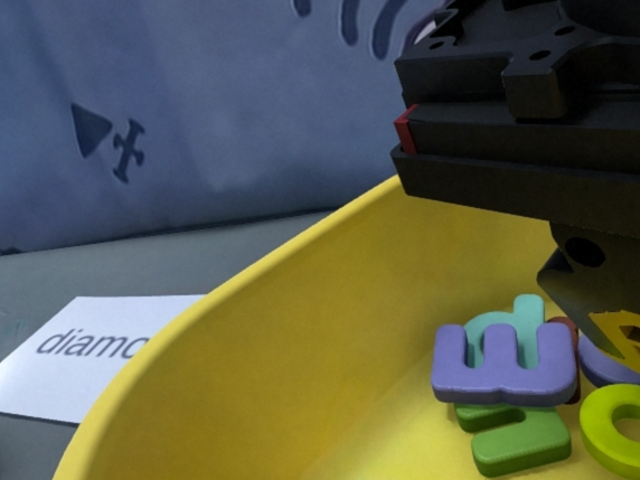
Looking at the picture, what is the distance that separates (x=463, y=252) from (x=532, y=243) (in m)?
0.021

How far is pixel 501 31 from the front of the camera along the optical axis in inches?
3.16

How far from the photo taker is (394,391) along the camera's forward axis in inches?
5.70

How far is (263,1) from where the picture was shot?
25.0 centimetres

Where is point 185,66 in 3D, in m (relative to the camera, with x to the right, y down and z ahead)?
(-0.072, -0.093, 0.268)

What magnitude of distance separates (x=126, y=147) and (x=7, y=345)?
12.6cm

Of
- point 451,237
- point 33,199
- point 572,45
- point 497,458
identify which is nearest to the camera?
point 572,45

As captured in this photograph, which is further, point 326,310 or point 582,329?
point 326,310

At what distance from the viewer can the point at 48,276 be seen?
1.054 feet

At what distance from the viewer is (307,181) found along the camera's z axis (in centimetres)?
28.7

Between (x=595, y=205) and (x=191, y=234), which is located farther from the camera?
(x=191, y=234)

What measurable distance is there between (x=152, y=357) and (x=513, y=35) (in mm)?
85

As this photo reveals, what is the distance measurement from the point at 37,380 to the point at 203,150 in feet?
0.473

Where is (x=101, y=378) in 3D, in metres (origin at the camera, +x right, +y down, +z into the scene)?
(-0.088, 0.056, 0.203)

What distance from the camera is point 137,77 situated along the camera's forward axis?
0.909 ft

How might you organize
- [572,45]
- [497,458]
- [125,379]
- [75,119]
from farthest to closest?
[75,119] → [497,458] → [125,379] → [572,45]

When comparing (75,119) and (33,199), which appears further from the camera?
(33,199)

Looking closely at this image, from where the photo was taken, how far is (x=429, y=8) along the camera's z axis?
24.0cm

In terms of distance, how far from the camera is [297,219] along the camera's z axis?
29.3cm

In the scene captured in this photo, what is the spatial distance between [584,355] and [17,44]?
1.098 ft

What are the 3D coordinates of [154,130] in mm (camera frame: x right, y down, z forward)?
(-95, -63, 289)

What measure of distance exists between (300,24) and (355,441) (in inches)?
7.96

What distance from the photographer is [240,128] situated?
278 millimetres
